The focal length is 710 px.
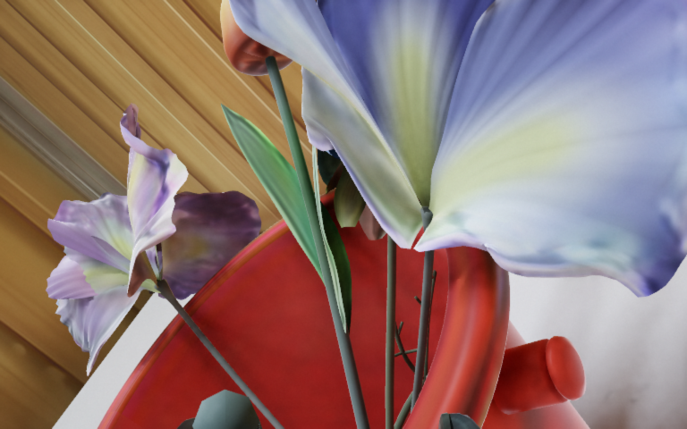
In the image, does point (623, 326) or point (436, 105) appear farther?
point (623, 326)

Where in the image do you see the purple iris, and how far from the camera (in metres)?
[103, 288], 0.323 metres

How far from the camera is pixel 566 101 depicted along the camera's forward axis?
5.68 inches

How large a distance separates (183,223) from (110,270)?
0.041m

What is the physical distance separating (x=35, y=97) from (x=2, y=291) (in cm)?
24.1

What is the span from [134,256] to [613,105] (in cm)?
21.4

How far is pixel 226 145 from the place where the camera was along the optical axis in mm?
713

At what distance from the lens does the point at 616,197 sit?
0.140 m

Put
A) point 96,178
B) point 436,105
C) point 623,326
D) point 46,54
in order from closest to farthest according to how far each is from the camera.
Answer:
point 436,105 < point 623,326 < point 46,54 < point 96,178

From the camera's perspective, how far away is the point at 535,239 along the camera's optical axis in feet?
0.508

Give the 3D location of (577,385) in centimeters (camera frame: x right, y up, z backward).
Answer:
(6.2, -4.5, -18.7)

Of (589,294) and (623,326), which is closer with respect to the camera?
(623,326)

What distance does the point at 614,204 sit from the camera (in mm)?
141

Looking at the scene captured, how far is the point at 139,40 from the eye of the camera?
64.1 centimetres

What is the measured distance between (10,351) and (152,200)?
67.6 cm

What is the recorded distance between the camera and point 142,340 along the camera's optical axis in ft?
2.678

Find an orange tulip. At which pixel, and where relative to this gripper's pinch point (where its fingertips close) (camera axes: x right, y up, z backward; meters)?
(334, 259), offset (-0.001, 0.015, -0.189)

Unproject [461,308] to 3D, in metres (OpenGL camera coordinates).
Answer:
(0.031, -0.025, -0.186)

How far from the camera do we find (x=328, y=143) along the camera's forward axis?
0.675ft
